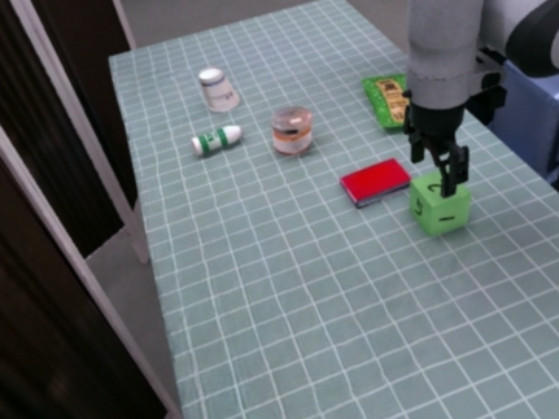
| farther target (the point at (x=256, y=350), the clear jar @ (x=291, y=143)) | The clear jar @ (x=291, y=143). |
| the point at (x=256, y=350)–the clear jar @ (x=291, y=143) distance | 43.9 cm. |
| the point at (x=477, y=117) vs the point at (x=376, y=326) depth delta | 61.5 cm. |
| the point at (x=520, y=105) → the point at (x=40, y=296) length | 103.1 cm. |
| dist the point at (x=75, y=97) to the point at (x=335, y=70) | 73.0 cm. |
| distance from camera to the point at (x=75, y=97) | 147.1 cm. |
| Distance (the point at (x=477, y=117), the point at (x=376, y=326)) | 83.7 cm. |
